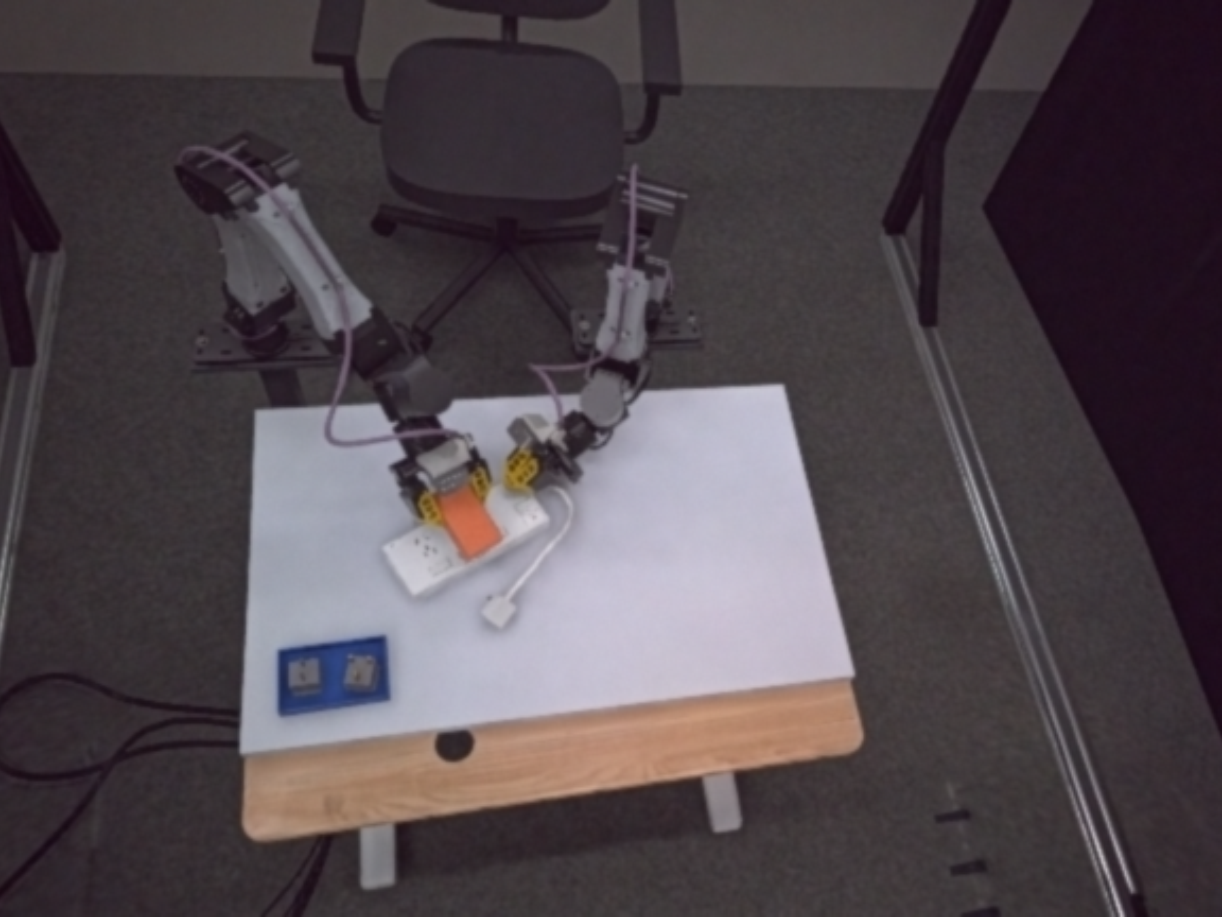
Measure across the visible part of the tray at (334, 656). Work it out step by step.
Physical span ≈ 13.3 cm
Edge pixels: (278, 683), (387, 668)
Span in the image = √((387 - 278)² + (683 - 668)²) = 110 px
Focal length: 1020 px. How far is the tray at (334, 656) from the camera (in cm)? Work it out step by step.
Depth = focal length · physical span / span in the image = 1020 · 13.3 / 110 = 123.3 cm
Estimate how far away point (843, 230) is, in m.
2.741
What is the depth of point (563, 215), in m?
2.013
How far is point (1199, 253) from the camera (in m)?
2.115
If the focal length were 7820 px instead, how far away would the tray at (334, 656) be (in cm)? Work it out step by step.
Depth = focal length · physical span / span in the image = 7820 · 13.3 / 110 = 945.5 cm
